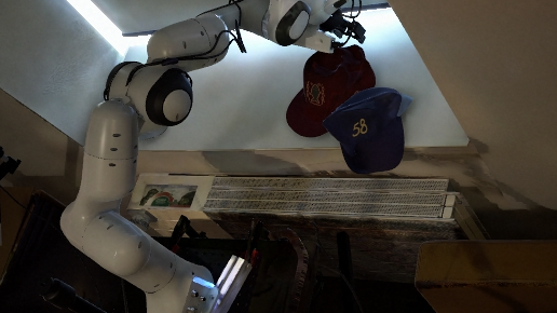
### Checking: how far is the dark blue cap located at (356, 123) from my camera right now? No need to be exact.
Approximately 1.9 m.

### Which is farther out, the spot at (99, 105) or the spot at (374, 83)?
My answer is the spot at (374, 83).

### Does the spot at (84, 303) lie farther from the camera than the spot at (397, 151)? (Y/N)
N

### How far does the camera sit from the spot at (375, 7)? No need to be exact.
Looks like 2.1 m.

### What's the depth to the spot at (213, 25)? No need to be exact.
I'd estimate 1.7 m.

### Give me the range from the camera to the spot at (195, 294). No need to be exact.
1.9 m or so.

